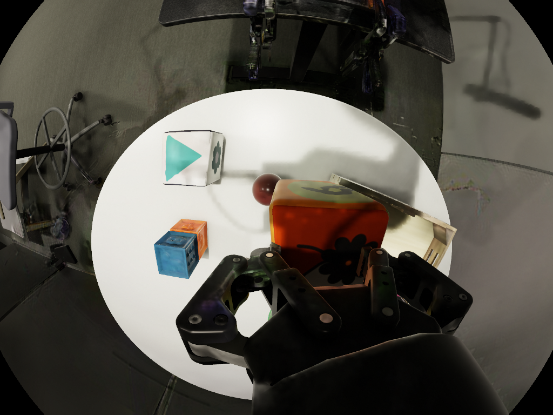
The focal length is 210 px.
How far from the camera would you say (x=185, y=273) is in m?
0.297

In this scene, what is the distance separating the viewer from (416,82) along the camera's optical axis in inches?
36.53

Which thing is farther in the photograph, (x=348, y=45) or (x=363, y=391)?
(x=348, y=45)

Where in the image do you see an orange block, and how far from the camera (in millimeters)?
[189,227], 352 millimeters

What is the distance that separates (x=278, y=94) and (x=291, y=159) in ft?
0.370

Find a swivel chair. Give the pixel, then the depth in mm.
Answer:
(52, 148), 743 mm

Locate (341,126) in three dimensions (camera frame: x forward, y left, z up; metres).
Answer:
(0.338, -0.112, 0.138)

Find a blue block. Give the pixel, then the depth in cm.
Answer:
[174, 244], 29.7 cm

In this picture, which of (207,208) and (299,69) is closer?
(207,208)

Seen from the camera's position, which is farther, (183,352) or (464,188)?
(464,188)

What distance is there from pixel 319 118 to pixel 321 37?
319mm

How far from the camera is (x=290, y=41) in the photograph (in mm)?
888

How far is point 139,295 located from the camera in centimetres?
44.5

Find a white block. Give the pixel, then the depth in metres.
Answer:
(186, 161), 0.277 metres

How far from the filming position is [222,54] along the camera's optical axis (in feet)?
2.977

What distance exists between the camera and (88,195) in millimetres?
1129

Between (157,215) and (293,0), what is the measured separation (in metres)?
0.476

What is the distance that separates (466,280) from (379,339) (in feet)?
4.050

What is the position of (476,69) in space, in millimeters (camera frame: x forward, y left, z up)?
(598, -1052, 726)

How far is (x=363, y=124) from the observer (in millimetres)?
336

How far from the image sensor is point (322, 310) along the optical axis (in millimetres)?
72
